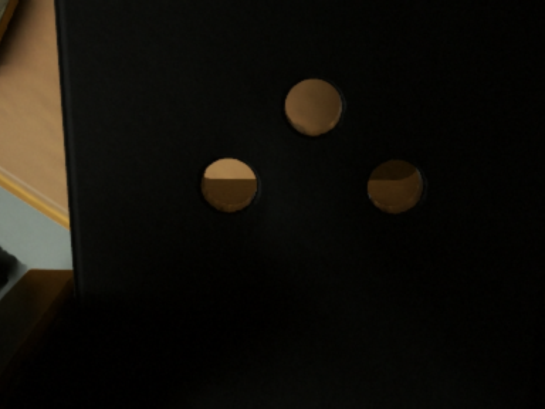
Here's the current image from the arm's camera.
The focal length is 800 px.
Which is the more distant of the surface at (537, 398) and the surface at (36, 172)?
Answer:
The surface at (36, 172).
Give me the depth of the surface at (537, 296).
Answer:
74mm.
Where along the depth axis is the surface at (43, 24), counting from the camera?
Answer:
136mm.
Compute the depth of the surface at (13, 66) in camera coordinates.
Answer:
138mm.
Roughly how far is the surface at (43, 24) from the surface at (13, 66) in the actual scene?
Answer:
9mm.
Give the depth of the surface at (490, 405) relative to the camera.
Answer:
77mm.
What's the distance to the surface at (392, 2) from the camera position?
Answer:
67mm.
